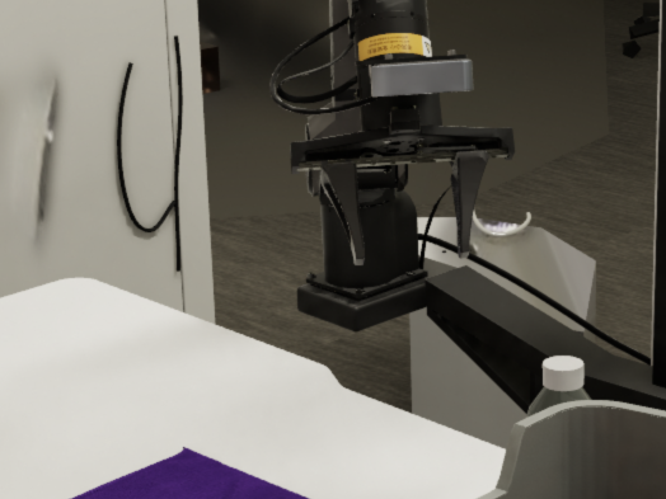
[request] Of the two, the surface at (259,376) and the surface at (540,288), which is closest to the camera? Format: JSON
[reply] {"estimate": "surface at (259,376)"}
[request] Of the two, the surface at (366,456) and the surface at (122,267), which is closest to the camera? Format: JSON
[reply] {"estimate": "surface at (366,456)"}
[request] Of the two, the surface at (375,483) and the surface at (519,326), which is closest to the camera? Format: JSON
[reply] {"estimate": "surface at (375,483)"}
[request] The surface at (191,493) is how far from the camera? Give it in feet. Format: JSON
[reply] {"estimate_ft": 5}
